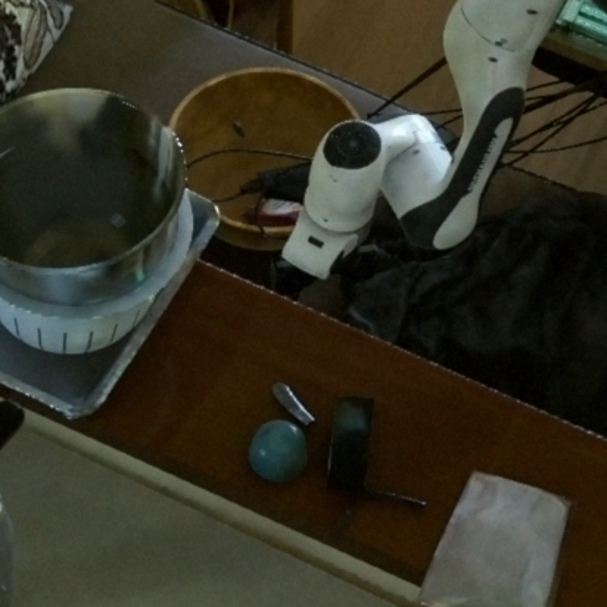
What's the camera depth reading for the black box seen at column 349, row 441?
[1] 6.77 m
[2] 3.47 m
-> 2
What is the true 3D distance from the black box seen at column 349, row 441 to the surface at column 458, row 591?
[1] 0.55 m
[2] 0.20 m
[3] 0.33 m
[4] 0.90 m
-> 2
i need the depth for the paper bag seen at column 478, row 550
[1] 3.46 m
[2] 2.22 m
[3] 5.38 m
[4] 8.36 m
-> 1
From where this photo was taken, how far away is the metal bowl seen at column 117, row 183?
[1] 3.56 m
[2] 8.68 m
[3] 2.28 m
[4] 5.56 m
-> 1
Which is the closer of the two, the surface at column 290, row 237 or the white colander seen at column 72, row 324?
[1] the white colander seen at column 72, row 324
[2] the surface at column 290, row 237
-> 1
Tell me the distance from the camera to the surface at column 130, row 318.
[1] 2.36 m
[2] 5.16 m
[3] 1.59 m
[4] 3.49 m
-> 4
